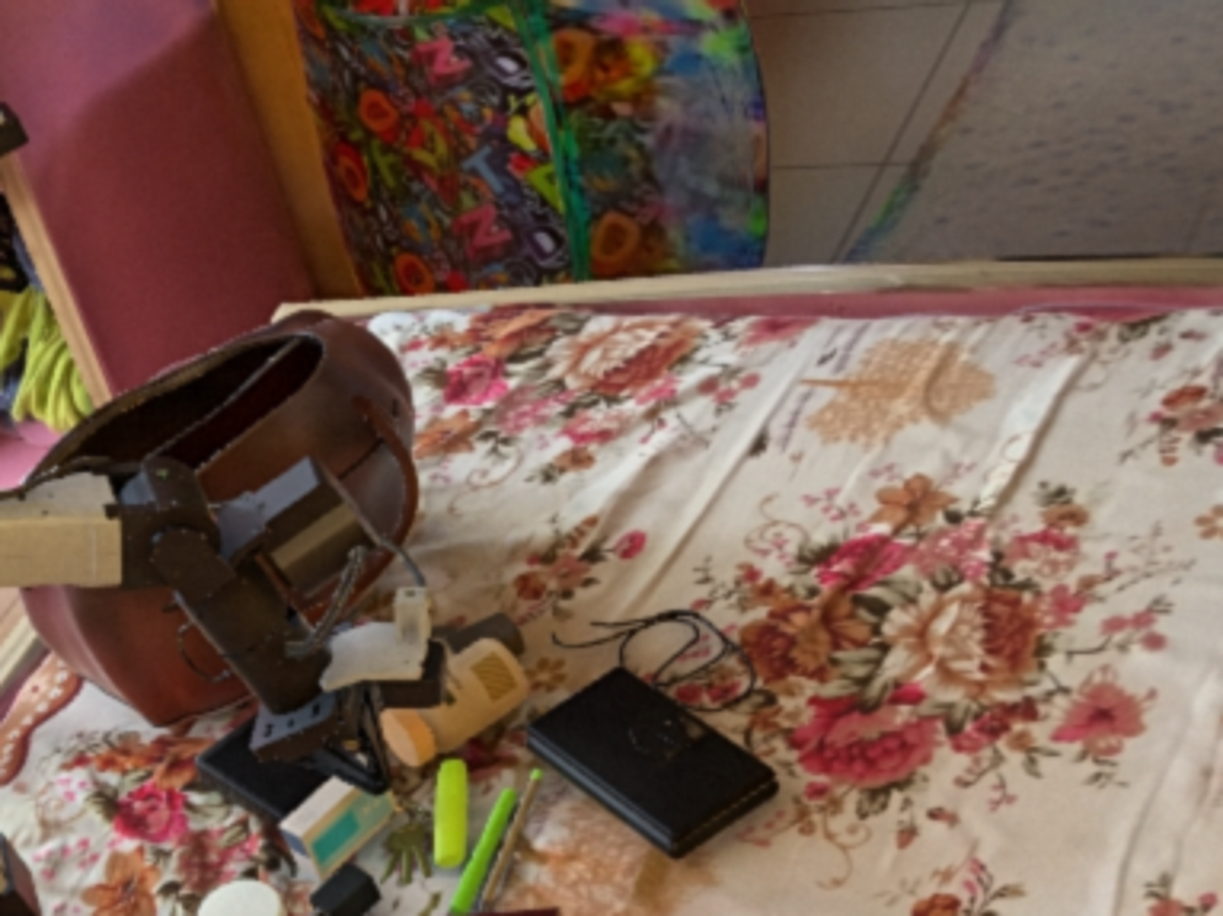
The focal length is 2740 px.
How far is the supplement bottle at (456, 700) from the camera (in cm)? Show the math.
Physical size ≈ 8.4 cm
Endpoints: (425, 722), (516, 661)
Size in pixels = √((516 - 425)² + (722 - 661)²) = 110 px
Depth = focal length · physical size / size in pixels = 2740 · 8.4 / 110 = 209.2 cm
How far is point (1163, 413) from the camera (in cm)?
208.0
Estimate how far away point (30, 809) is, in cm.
209.4
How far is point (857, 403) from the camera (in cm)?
222.0
